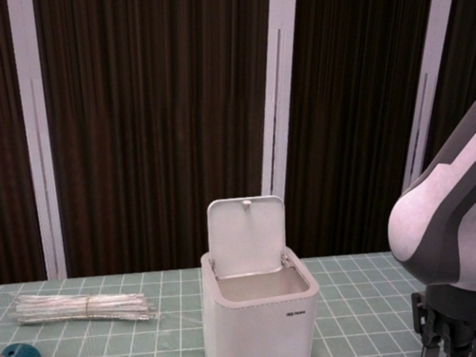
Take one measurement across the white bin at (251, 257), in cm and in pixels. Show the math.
Actual span ≈ 14.8 cm
Edges: (202, 276), (312, 276)
Span in pixels = 312 − 202 = 110 px
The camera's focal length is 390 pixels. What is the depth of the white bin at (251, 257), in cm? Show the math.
Distance = focal length × actual span / span in pixels = 390 × 14.8 / 110 = 52.5 cm
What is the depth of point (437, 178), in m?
0.343
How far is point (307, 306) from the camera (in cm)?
49.2
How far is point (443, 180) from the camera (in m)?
0.334
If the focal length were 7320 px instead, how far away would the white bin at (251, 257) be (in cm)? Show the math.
Distance = focal length × actual span / span in pixels = 7320 × 14.8 / 110 = 984.9 cm
